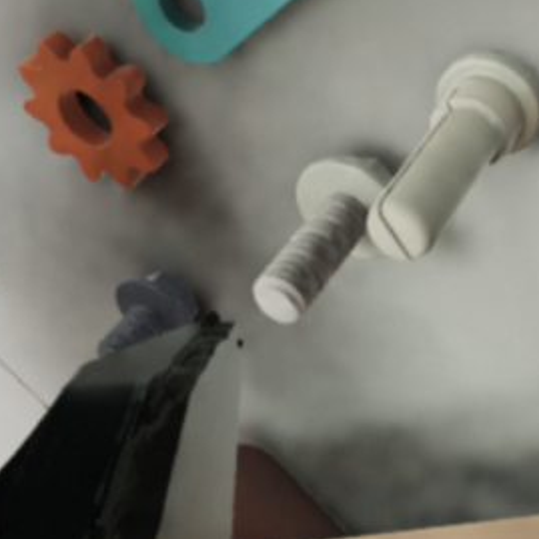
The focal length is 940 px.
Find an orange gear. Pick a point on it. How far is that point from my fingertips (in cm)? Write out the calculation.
Where the fingertips would meet: at (451, 348), depth ≈ 10.5 cm
Orange gear: at (67, 135), depth ≈ 31.5 cm
Forward = object depth - fingertip depth = 31.5 - 10.5 = 21.0 cm
Right of the fingertips ≈ -10.8 cm
Down from the fingertips ≈ -4.9 cm
Distance = √(forward² + right² + down²) = √(21.0² + (-10.8)² + (-4.9)²) = 24.1 cm
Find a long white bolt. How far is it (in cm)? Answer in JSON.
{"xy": [303, 271], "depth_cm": 24.2}
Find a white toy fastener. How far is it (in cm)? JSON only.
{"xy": [509, 113], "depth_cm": 22.4}
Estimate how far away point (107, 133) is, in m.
0.318
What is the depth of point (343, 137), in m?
0.270
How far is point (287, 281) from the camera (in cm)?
23.8
